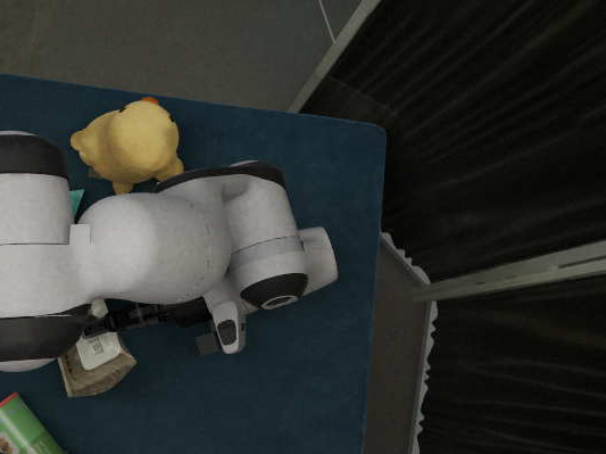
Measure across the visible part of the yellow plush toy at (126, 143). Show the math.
Actual size ≈ 10.4 cm
Edge pixels: (113, 111), (143, 180)
Size in the image = sqrt((143 - 113)^2 + (180 - 111)^2) = 75 px
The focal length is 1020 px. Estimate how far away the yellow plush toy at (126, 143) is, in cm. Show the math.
Distance = focal length * actual size / size in the image = 1020 * 10.4 / 75 = 141.4 cm
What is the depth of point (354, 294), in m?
1.558
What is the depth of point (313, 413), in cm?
152.1
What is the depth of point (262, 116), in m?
1.567
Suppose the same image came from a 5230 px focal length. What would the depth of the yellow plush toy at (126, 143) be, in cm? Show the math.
Distance = focal length * actual size / size in the image = 5230 * 10.4 / 75 = 725.2 cm
